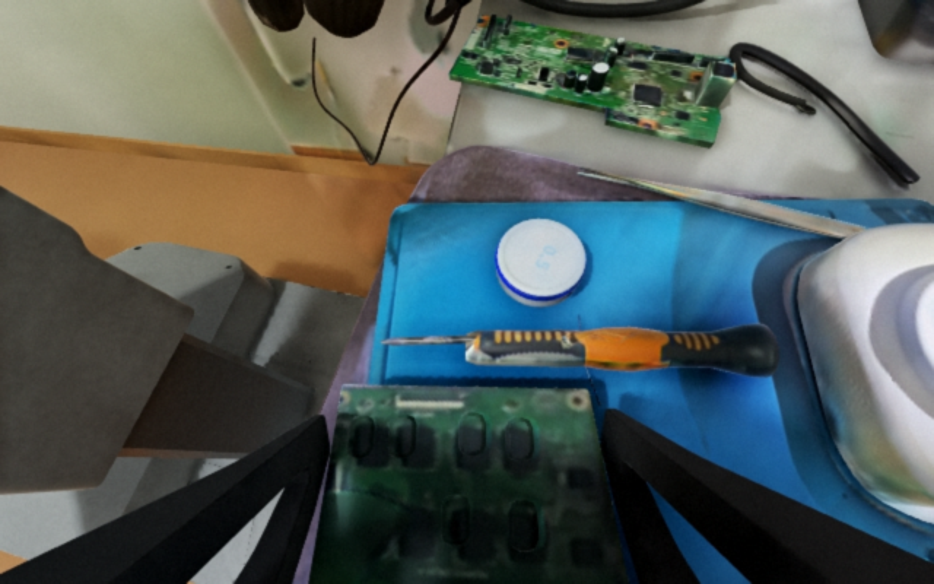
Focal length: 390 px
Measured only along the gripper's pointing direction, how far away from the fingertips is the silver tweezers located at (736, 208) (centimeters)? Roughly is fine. 7
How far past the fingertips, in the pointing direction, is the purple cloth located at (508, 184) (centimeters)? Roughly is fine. 9
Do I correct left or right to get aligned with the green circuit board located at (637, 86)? right
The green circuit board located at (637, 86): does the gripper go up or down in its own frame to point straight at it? up
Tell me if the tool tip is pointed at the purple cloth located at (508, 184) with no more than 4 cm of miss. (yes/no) no
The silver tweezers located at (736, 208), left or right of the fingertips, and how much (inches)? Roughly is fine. 4 to the right
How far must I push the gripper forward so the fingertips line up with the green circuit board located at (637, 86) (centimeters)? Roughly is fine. 13
